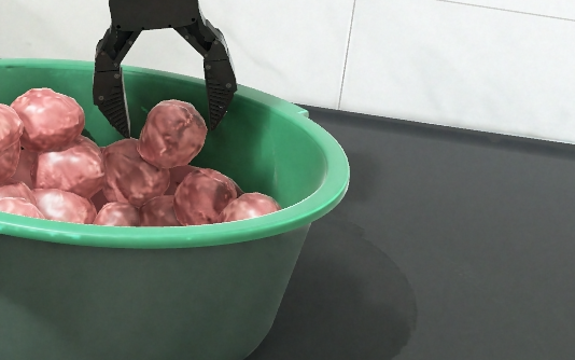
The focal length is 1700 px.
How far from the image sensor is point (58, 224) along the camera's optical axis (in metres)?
1.30

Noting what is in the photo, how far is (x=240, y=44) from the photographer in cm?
206.5

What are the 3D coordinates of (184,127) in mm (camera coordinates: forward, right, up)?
(1627, -98, 50)

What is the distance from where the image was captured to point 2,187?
1610mm

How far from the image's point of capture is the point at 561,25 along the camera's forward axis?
6.619 ft

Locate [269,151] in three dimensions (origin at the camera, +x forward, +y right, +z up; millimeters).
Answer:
(1631, -17, 27)

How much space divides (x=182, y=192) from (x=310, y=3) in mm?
493

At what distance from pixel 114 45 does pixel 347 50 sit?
0.52 m

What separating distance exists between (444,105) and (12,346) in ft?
2.74

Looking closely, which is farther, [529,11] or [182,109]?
[529,11]

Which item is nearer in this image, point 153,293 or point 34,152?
point 153,293

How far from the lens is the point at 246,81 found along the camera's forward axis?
2.08 metres

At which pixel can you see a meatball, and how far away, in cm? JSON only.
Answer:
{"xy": [168, 142], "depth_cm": 162.4}

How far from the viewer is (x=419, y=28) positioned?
2036 mm

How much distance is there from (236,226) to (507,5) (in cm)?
77.7

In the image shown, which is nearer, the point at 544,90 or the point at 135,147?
the point at 135,147

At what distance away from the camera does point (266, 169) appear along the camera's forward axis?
1.63m

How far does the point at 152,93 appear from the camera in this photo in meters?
1.69
